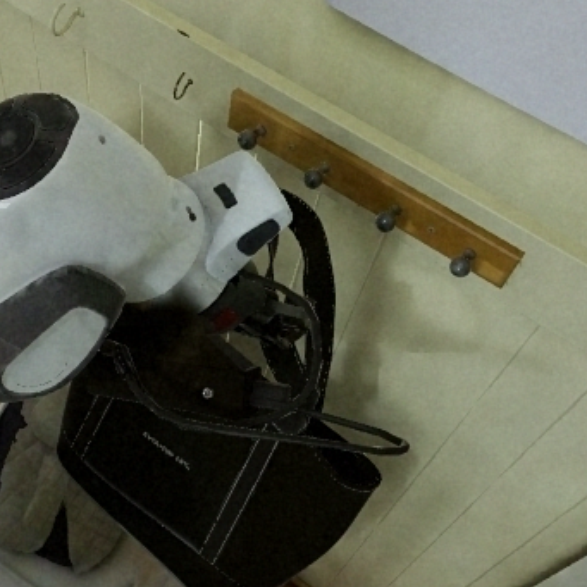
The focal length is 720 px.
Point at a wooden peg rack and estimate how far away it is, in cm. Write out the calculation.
Location: (386, 193)
Endpoints: (230, 106), (512, 270)
Apparent span = √((512 - 230)² + (270 - 106)²) = 326 px
Actual span ≈ 31.4 cm
Depth = focal length × actual span / apparent span = 720 × 31.4 / 326 = 69.3 cm
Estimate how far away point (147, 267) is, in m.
0.43
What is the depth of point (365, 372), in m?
0.93
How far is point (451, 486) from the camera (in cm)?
98.7
